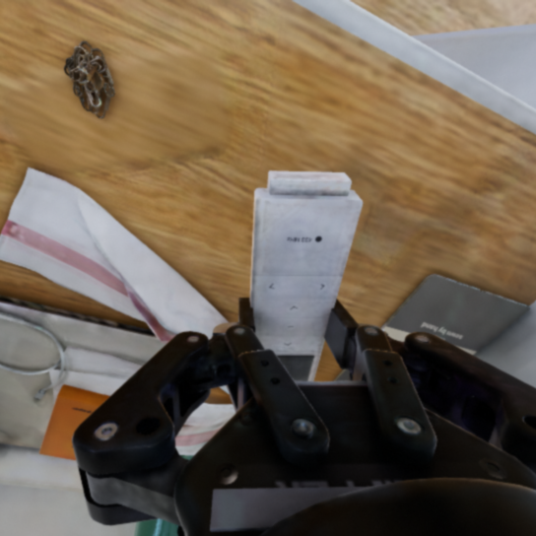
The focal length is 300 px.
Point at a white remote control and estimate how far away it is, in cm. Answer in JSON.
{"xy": [311, 233], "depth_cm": 12.8}
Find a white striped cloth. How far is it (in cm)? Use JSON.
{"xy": [65, 216], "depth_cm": 24.1}
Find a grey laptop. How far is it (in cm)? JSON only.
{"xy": [123, 347], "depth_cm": 32.5}
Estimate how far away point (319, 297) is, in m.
0.15
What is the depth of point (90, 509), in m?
0.08
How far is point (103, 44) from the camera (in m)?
0.18
